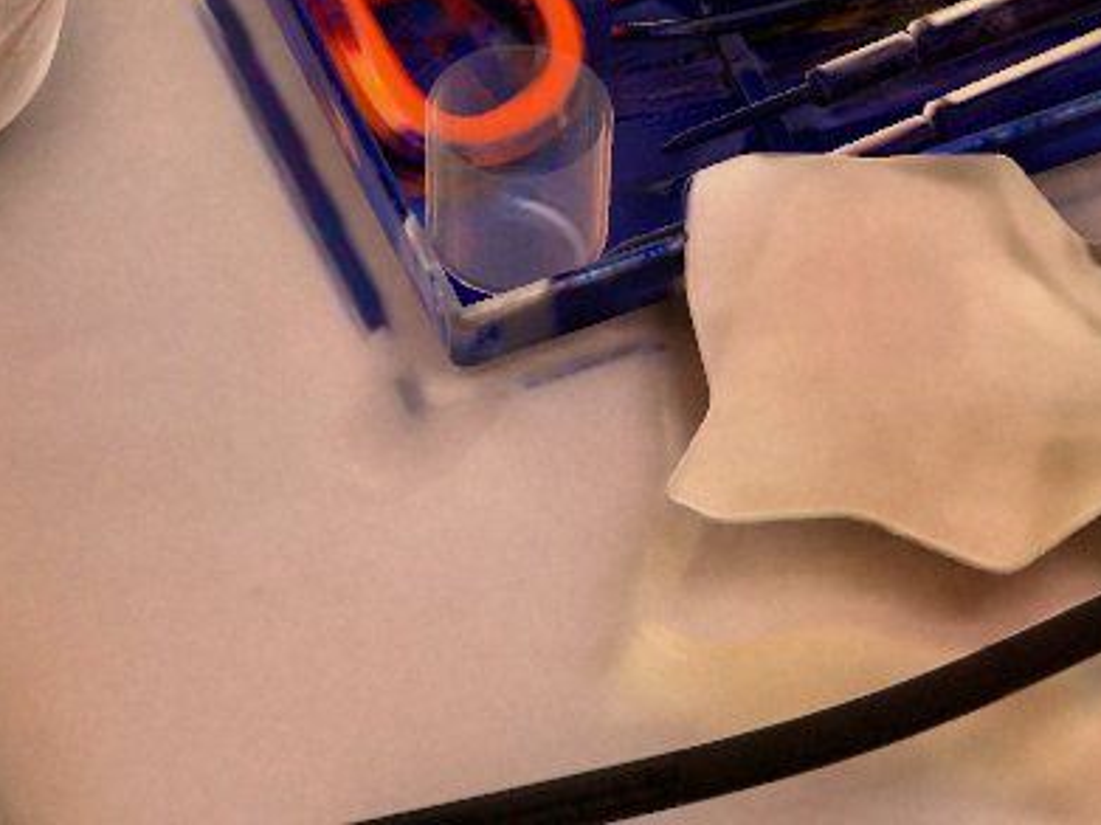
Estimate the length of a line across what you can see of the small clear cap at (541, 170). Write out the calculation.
Physical span ≈ 2.0 cm
Edges: (425, 170), (611, 170)
Span in the image = 611 - 425 = 186 px
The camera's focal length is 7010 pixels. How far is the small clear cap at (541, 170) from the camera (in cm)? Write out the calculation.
Depth = focal length * physical span / span in the image = 7010 * 2.0 / 186 = 75.4 cm
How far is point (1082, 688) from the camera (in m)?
0.72
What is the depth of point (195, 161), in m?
0.78
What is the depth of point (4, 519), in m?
0.74
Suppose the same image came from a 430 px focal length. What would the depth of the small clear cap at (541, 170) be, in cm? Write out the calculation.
Depth = focal length * physical span / span in the image = 430 * 2.0 / 186 = 4.6 cm
